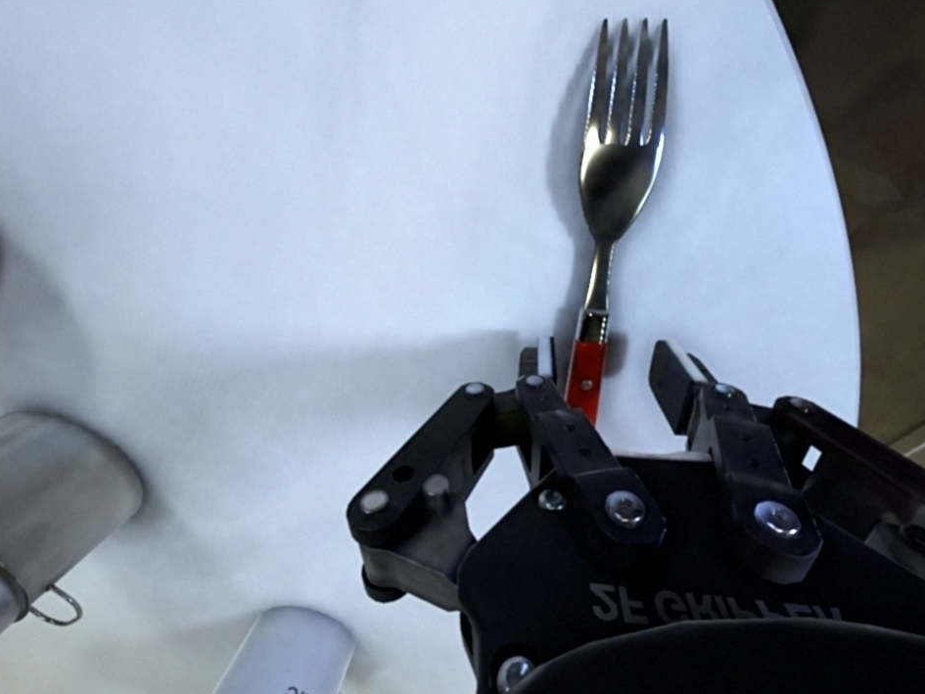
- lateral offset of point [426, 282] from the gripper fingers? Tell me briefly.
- It's 76 mm to the left.
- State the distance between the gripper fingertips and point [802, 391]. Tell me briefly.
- About 98 mm.
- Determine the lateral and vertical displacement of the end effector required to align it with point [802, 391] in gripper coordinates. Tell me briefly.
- It's 95 mm to the right and 19 mm down.
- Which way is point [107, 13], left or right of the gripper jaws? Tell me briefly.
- Pretty sure it's left.
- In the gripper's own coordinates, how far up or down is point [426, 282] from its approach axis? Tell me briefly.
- Approximately 28 mm up.
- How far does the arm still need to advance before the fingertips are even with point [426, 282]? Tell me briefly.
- About 10 mm.
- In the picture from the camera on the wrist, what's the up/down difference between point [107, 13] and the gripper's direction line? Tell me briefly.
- Target offset 119 mm up.
